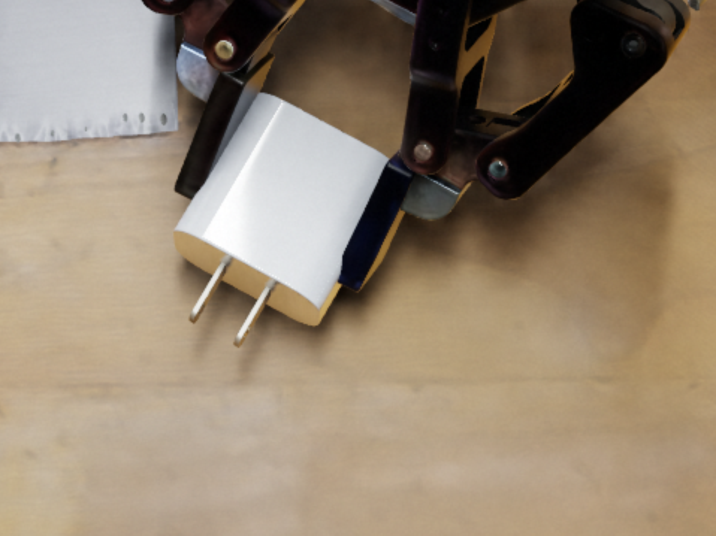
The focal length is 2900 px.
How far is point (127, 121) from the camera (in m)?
0.748
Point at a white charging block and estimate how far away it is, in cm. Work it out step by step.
Location: (274, 173)
Endpoints: (199, 190), (340, 266)
Apparent span = sqrt((340 - 199)^2 + (266 - 190)^2) = 160 px
Real span: about 4.0 cm
Distance = focal length * real span / apparent span = 2900 * 4.0 / 160 = 72.5 cm
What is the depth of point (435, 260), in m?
0.744
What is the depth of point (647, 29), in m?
0.664
